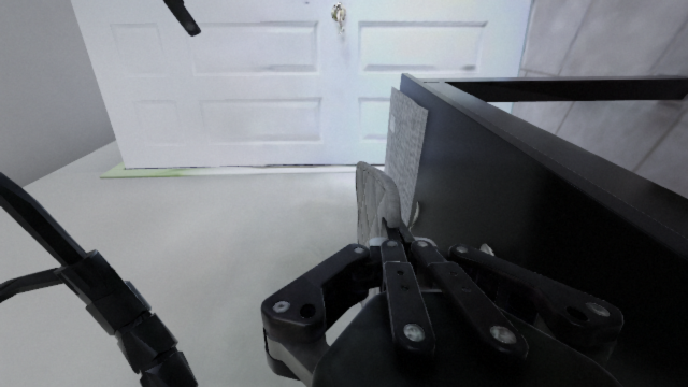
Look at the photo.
what is distance of the large grey woven placemat located at <403, 127> to the camera
(in cm)
Answer:
57.5
what is distance of the small grey quilted mat located at <374, 192> to the camera
(in cm)
Answer:
20.7
what is distance of the point at <521, 360> to the camera
(in cm)
Answer:
6.0
what is distance of the point at <644, 238> to the camera
(in cm)
Answer:
12.6
what is distance of the point at <651, 247> to the camera
(in cm)
Answer:
12.3
